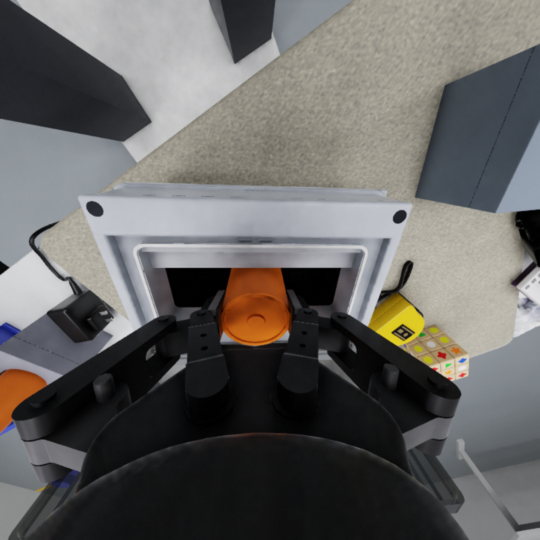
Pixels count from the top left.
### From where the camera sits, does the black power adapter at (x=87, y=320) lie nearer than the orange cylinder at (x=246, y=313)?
No

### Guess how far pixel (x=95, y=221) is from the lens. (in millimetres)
107

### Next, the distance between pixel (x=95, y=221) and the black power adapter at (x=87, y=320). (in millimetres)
245

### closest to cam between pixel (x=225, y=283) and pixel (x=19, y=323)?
pixel (x=225, y=283)

